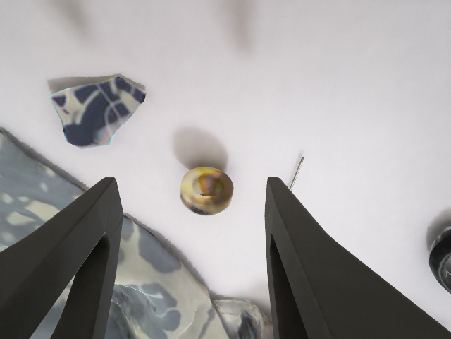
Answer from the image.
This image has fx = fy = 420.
**Is the spot at (42, 150) right of the gripper or left of it?**
Left

**Fingertips to the small round trinket, what's the distance, in cm? A rough figure will do.**
About 3 cm

**left or right to line up w/ the small blue fabric scrap?**
Left

**What is the forward (approach-axis) distance from the jaw tips to the small blue fabric scrap, in cm? A rough figure will do.**
About 3 cm

**Distance from the jaw tips to the spot at (426, 129) along the approach axis, in cm? A rough figure will do.**
About 3 cm

**Tell me how far the end effector's fingertips are from the spot at (306, 72). Use cm. A rough figure will do.**
About 5 cm

**What is the forward (approach-axis) distance from the jaw tips to the spot at (42, 150), in cm? A rough figure will do.**
About 4 cm

